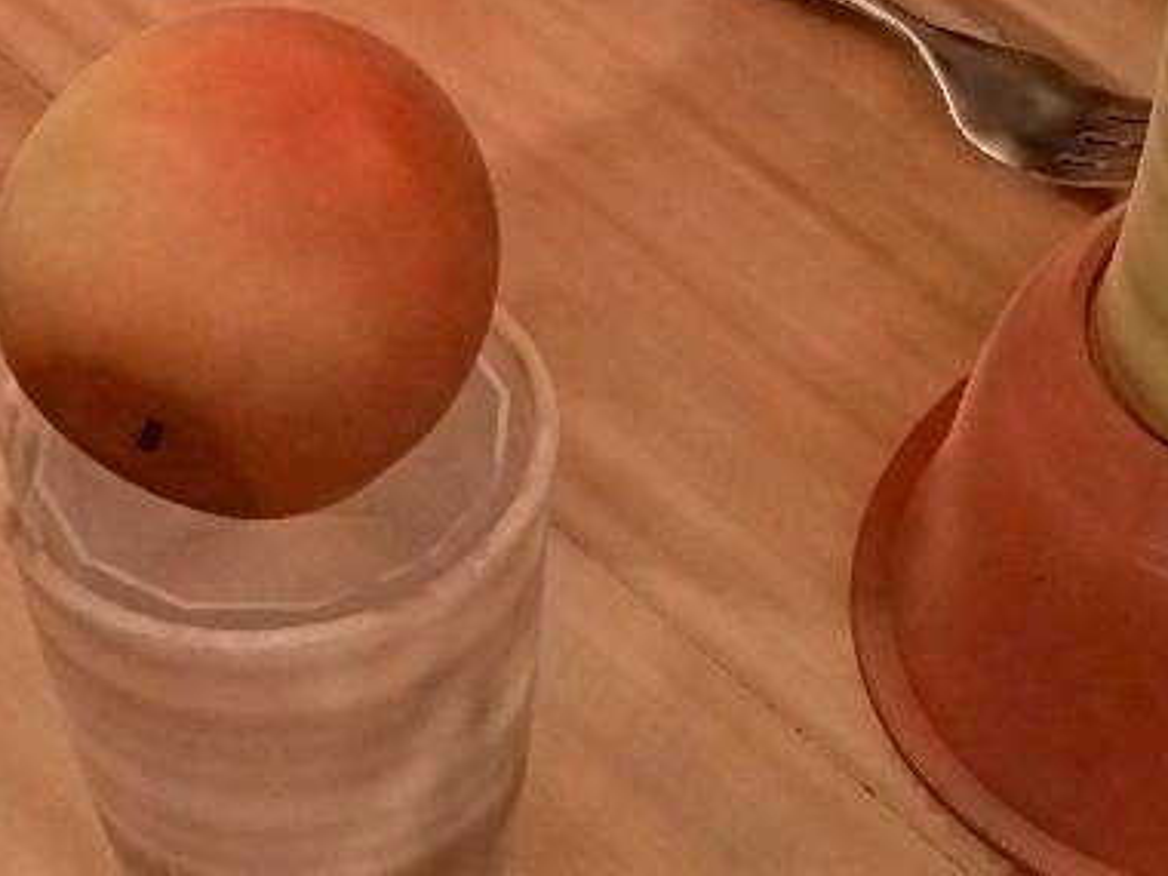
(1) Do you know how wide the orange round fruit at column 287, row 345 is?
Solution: Around 7.4 centimetres across.
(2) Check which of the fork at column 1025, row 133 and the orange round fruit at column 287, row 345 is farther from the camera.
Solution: The more distant is the fork.
